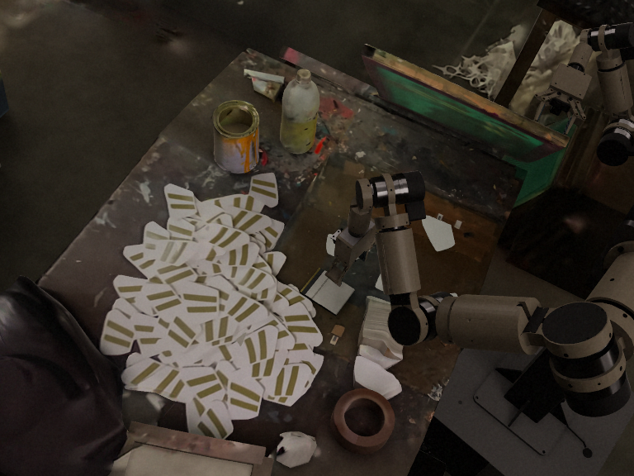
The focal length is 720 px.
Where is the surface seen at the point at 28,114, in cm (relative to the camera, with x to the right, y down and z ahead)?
(-111.9, -47.9, 284.0)

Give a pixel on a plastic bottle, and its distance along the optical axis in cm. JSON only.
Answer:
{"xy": [293, 120], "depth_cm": 171.1}

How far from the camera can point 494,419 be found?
206.2cm

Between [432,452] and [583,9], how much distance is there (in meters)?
1.474

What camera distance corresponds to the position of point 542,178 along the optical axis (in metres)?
2.392

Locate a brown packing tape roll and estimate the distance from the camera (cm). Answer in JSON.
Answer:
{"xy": [352, 438], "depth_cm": 136.9}

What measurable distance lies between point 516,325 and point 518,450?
0.986 meters

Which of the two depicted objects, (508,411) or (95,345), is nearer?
(95,345)

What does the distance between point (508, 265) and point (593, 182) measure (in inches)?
20.07

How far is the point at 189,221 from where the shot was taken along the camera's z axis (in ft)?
5.411

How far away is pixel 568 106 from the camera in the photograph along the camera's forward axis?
163.3cm

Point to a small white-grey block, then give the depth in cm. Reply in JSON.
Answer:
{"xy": [332, 299], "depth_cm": 158.0}

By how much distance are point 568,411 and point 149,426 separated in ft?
4.282

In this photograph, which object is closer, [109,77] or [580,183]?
[580,183]

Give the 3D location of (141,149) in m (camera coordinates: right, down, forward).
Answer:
(-0.678, -0.340, 2.814)

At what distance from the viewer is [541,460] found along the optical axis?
79.13 inches

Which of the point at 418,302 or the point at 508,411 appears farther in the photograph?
the point at 508,411

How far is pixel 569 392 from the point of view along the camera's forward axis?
3.875 ft

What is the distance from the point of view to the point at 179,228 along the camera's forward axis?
1.637 metres

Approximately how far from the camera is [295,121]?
1711 millimetres

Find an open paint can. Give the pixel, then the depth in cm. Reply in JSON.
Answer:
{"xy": [229, 156], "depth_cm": 169.8}
